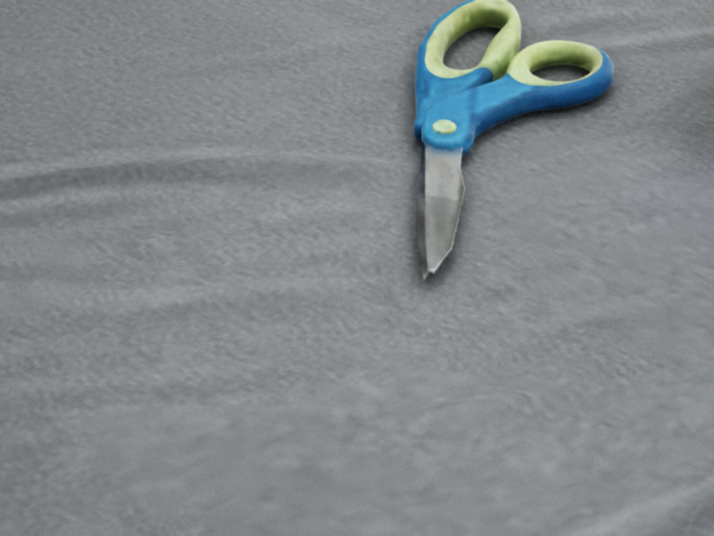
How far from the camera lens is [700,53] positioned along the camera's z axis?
687 mm

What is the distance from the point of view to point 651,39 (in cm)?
69.8

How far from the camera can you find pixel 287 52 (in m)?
0.697

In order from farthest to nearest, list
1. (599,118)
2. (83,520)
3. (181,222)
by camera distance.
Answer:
(599,118) → (181,222) → (83,520)

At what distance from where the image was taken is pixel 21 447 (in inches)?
19.44

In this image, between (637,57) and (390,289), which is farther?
(637,57)

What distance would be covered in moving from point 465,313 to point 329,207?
0.278 ft

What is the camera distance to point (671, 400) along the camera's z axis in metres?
0.502

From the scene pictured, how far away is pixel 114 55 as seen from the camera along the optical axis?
27.54 inches

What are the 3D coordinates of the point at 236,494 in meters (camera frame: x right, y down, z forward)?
(-0.038, 0.072, 0.474)

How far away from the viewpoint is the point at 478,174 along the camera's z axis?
0.613 metres

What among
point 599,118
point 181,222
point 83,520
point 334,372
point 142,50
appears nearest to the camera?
point 83,520

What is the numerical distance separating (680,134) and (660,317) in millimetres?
124

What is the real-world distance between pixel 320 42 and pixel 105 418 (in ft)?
0.857

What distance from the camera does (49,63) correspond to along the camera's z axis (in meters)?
0.694

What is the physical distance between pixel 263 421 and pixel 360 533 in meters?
0.060

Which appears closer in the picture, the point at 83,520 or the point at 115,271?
the point at 83,520

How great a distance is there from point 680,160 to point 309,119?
0.159 m

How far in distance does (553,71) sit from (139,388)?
265mm

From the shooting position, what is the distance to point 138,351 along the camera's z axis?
1.741 ft

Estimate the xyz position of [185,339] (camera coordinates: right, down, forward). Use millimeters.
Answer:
(-61, 25, 535)

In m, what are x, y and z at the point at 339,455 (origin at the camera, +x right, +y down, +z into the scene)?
(-0.006, 0.061, 0.486)
